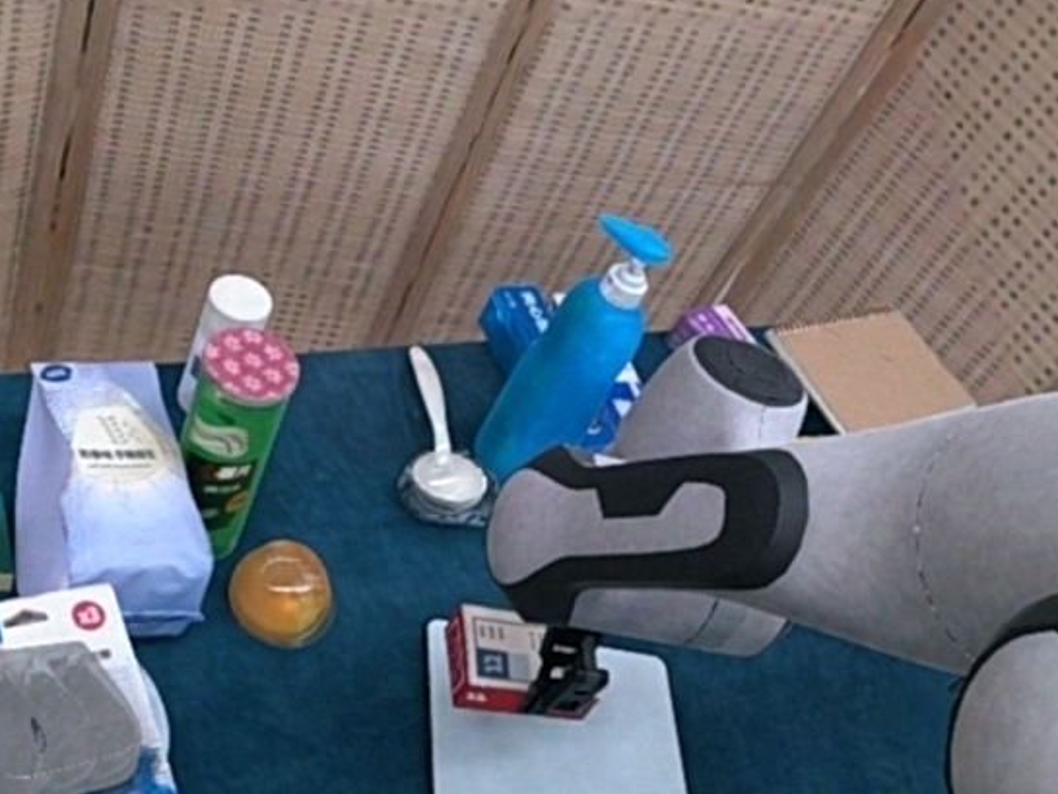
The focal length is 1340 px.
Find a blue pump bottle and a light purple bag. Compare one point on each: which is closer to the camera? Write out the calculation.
Blue pump bottle: pixel (552, 408), depth ≈ 116.0 cm
Light purple bag: pixel (125, 472), depth ≈ 99.4 cm
Compare the depths: 99.4 < 116.0
Closer: light purple bag
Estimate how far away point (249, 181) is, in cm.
171.3
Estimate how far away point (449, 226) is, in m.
1.843
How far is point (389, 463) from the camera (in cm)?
123.7
